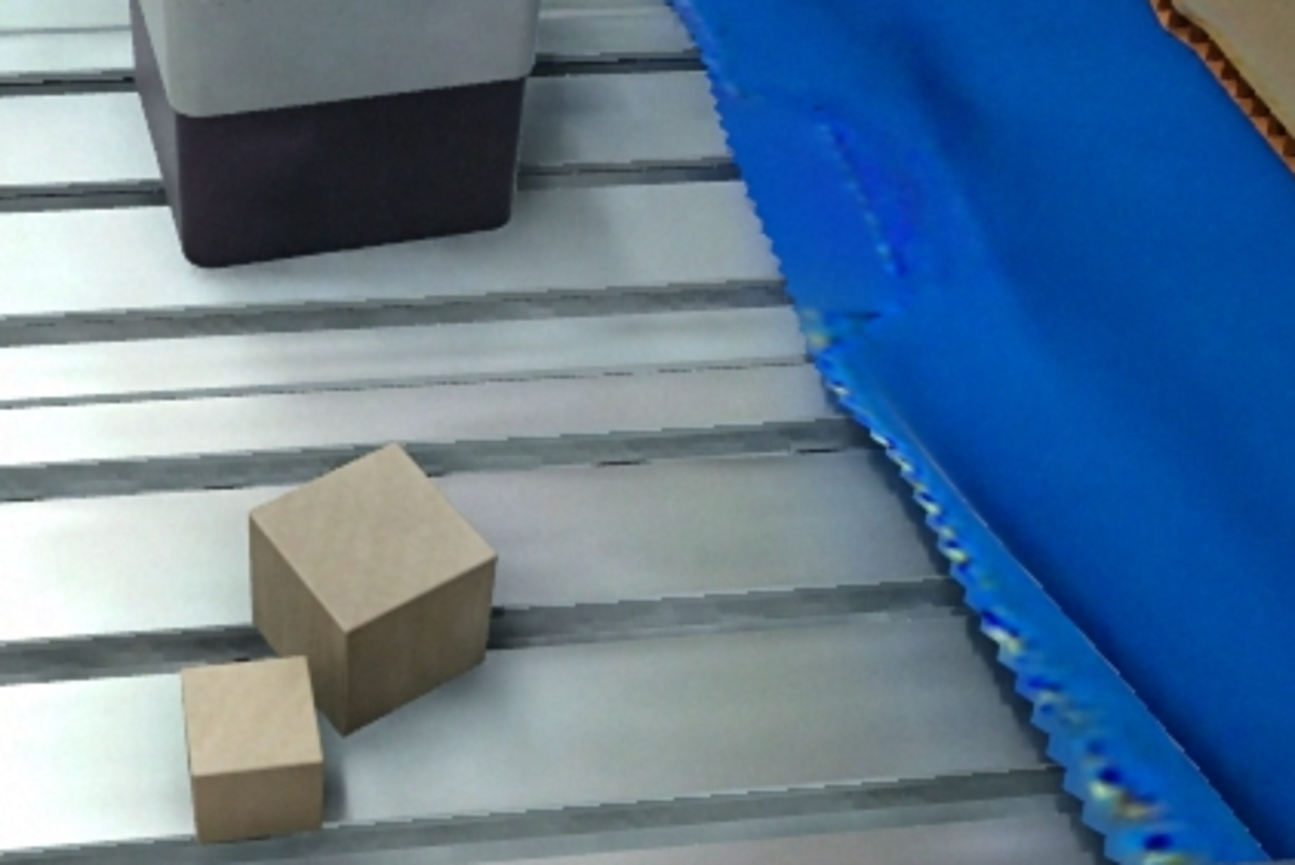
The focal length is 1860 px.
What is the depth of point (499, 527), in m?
0.33
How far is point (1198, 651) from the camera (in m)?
0.32
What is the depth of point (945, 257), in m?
0.38
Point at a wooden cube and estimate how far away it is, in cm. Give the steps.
Position in the image: (392, 555)
Endpoints: (316, 480), (430, 692)
Size in pixels = sqrt((430 - 316)^2 + (692 - 480)^2) = 241 px
Actual size: about 4.0 cm
Distance from the camera = focal length * actual size / size in pixels = 1860 * 4.0 / 241 = 30.9 cm
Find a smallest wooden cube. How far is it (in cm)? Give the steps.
Position in the image: (262, 755)
Endpoints: (245, 662), (263, 836)
Size in pixels = sqrt((263 - 245)^2 + (836 - 662)^2) = 175 px
Actual size: about 2.7 cm
Distance from the camera = focal length * actual size / size in pixels = 1860 * 2.7 / 175 = 28.7 cm
